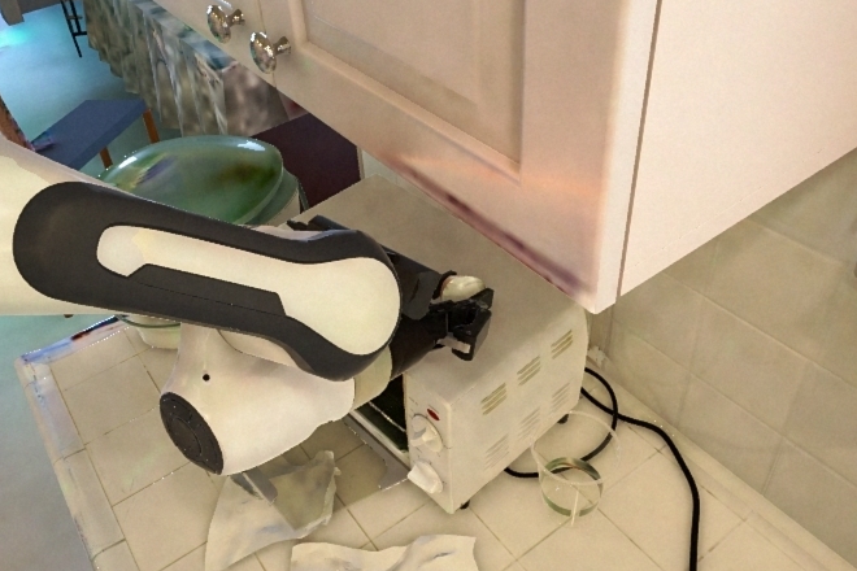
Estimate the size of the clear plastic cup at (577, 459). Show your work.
Real size ≈ 12.3 cm
Edge pixels: (567, 410), (591, 520)
Apparent size = √((591 − 567)² + (520 − 410)²) = 113 px
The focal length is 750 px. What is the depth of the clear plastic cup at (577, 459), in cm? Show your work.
Distance = focal length × real size ÷ apparent size = 750 × 12.3 ÷ 113 = 81.6 cm
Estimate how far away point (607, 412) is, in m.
0.92
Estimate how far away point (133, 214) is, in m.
0.39
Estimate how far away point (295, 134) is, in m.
2.01
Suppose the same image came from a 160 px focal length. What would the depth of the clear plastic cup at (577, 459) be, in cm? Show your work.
Distance = focal length × real size ÷ apparent size = 160 × 12.3 ÷ 113 = 17.4 cm
